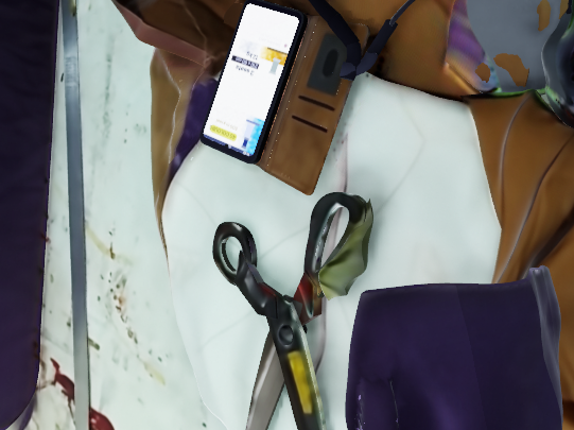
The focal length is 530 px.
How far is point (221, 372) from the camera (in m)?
0.561
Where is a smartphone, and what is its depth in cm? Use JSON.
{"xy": [263, 99], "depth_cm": 54.2}
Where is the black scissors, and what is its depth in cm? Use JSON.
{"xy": [327, 281], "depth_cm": 45.6}
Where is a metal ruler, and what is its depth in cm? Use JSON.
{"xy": [75, 118], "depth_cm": 76.5}
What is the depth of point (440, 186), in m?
0.456
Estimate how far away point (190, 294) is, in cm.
59.3
